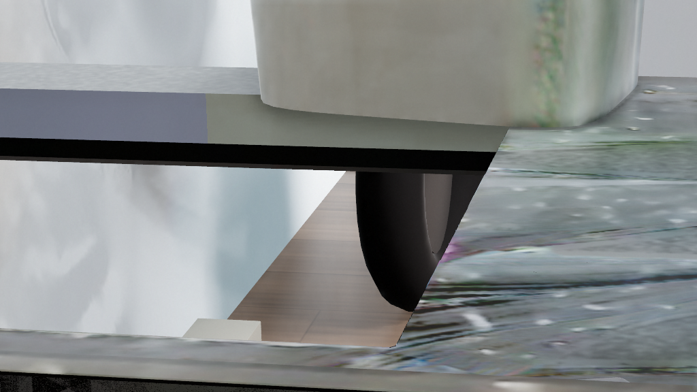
Range to point (580, 135)? Report lengths in millimetres. Reply in plain English. 1126 mm from the camera.
What's the camera-distance offset of point (674, 208) beyond point (683, 307)? Report lengths in millimetres. Reply in plain English. Looks like 130 mm.
Looking at this photo, what's the depth of point (407, 345)? Report lengths in millimetres. Reply in plain English. Depth: 832 mm.
what depth is point (519, 350) at
Report lengths in millimetres. Reply in plain English. Approximately 823 mm.
From where this photo was taken, how far away is point (436, 380)? Report lengths in millimetres. Reply in plain English. 671 mm from the camera.
Quick check: how far is point (407, 345) from point (436, 380)? Report lengths in millimetres. Reply in plain English. I'd say 162 mm.
